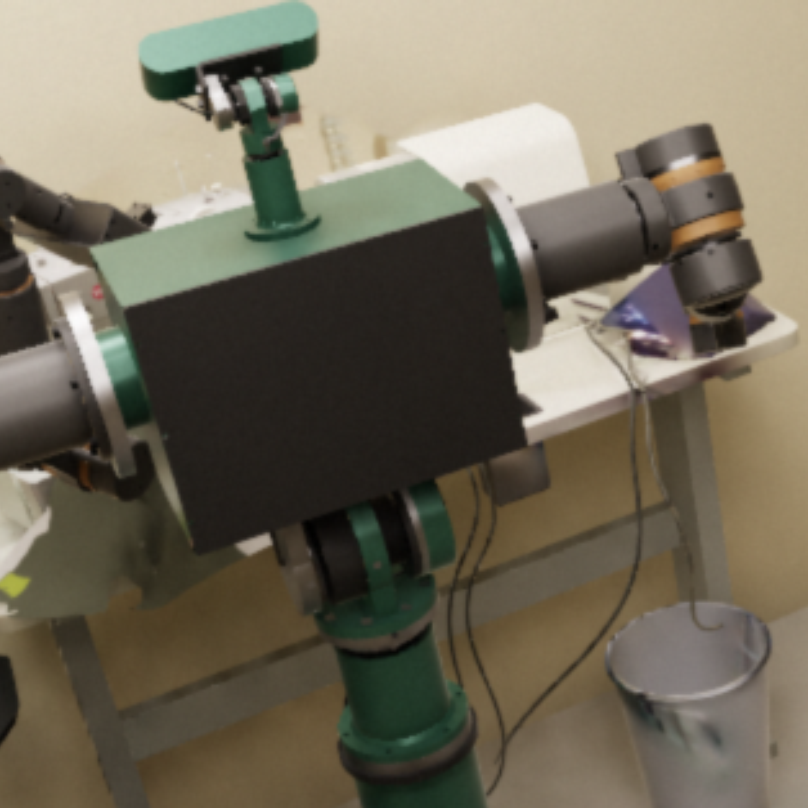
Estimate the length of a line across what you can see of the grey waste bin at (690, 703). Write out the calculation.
Physical size ~ 20.2 cm
Edges: (628, 725), (768, 725)
Size in the image = 768 - 628 = 140 px
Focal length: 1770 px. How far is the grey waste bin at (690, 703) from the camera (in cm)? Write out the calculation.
Distance = focal length * physical size / size in the image = 1770 * 20.2 / 140 = 255.4 cm
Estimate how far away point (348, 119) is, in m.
2.39
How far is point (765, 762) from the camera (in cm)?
258.1
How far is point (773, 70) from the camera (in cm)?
267.6
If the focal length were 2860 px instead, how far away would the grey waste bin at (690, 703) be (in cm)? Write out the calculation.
Distance = focal length * physical size / size in the image = 2860 * 20.2 / 140 = 412.7 cm
